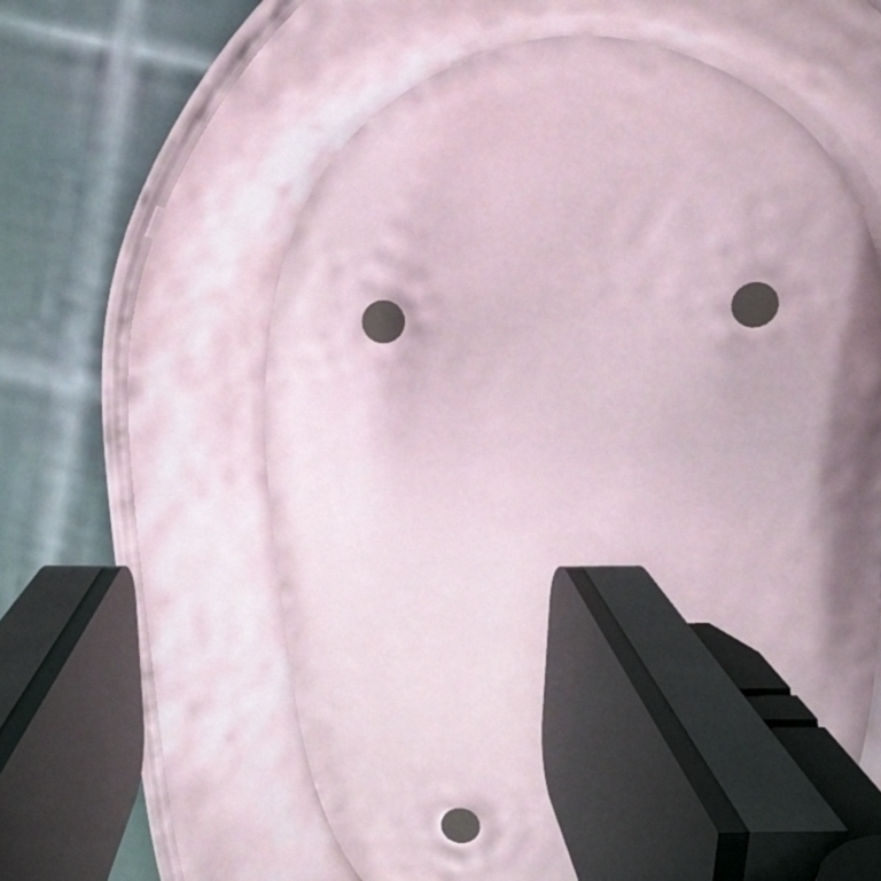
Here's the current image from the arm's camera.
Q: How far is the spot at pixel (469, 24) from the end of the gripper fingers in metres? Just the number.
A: 0.082
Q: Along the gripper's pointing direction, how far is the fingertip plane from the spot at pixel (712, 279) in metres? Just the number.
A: 0.054
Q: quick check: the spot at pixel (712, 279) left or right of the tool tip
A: right
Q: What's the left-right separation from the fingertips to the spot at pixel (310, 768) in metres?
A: left: 0.005
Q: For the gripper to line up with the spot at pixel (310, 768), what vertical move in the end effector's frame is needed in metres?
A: down: 0.045
